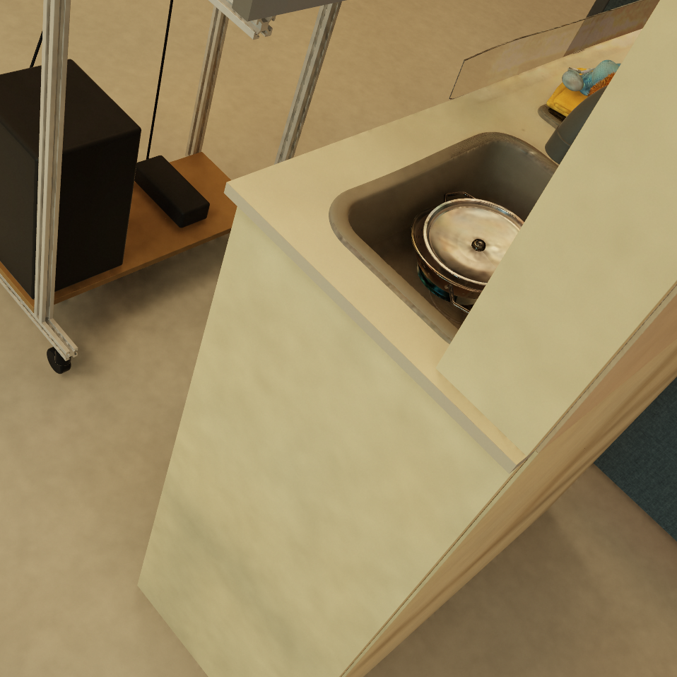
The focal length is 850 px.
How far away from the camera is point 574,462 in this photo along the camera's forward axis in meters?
0.909

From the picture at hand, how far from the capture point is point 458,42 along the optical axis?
91.51 inches

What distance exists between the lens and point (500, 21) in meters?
2.478

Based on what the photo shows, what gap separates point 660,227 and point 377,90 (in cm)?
173.0

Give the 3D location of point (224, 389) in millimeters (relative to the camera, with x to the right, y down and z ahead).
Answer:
(-100, 45, 744)

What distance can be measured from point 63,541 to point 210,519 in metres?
0.346

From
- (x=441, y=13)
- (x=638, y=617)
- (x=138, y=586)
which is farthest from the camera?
(x=441, y=13)

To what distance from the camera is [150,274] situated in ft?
4.800

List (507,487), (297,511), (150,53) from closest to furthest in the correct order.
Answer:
(507,487)
(297,511)
(150,53)

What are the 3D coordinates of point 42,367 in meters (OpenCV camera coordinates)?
(-0.448, 0.044, 1.275)

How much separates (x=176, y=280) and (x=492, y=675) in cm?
80.9

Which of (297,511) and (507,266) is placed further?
(297,511)

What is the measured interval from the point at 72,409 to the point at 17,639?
350 millimetres

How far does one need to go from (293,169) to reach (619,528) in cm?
100.6

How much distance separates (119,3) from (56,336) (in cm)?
107.3

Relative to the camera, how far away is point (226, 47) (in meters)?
1.987

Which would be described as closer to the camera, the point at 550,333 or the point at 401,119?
the point at 550,333

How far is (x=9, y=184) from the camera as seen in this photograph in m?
1.136

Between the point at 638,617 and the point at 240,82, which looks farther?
the point at 240,82

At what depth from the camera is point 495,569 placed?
1280 millimetres

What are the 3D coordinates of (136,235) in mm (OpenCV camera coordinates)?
(-330, -167, 1388)

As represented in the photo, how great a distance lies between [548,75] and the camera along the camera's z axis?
85.2cm

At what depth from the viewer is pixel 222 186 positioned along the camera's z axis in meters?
1.530
